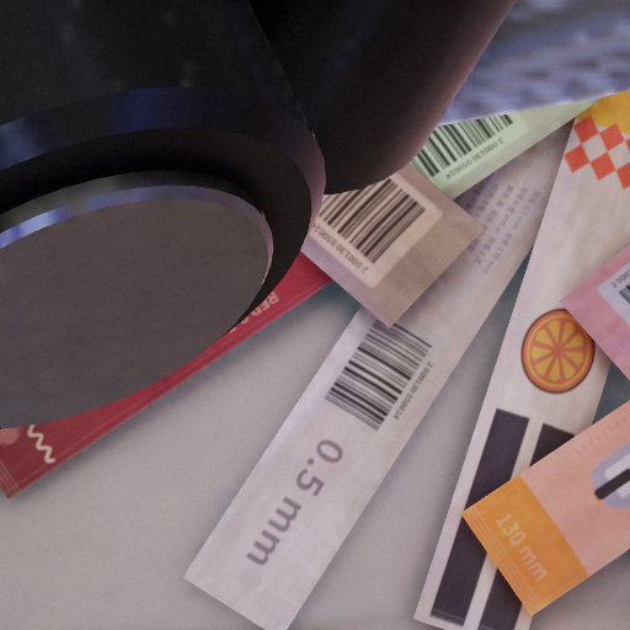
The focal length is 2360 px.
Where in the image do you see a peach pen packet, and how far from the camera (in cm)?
(559, 535), 54.3 cm

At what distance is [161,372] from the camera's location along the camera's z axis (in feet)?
0.92

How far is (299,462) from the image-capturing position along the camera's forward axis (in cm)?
55.3

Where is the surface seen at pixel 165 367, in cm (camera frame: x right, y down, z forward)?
(-1.8, 0.6, 28.0)

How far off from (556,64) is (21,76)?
0.12 metres

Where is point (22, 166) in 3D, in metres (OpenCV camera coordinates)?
(-0.030, -0.015, 0.240)

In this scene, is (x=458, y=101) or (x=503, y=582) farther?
(x=503, y=582)

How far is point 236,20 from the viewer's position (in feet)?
0.85

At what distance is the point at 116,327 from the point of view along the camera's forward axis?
0.877ft

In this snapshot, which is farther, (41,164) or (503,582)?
(503,582)

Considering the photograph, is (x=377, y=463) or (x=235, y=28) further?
(x=377, y=463)

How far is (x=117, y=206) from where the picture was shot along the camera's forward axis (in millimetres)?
245

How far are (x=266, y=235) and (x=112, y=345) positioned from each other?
23 millimetres

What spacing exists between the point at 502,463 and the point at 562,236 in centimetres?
5.7

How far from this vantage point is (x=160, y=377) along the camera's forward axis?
0.925ft

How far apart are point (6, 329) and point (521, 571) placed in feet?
0.99

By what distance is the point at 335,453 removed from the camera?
553mm

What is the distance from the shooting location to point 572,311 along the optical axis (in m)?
0.56
